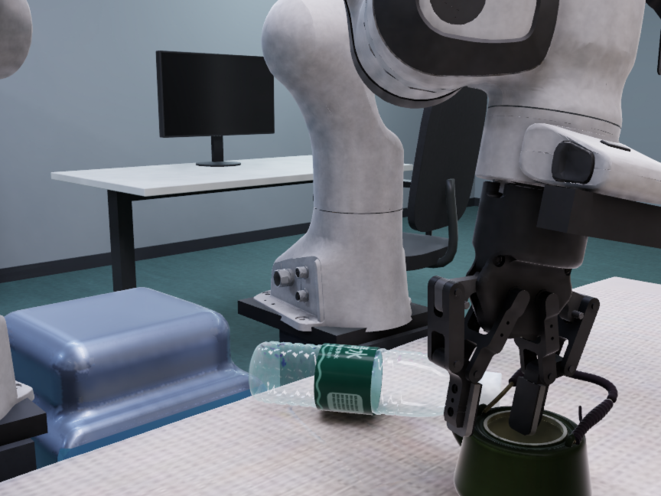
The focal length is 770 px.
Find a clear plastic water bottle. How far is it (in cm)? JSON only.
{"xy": [379, 375], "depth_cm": 67.4}
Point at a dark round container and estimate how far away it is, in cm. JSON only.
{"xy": [498, 489], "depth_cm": 51.8}
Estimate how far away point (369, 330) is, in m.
0.91
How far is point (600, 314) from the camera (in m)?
1.03
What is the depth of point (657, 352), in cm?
88.5
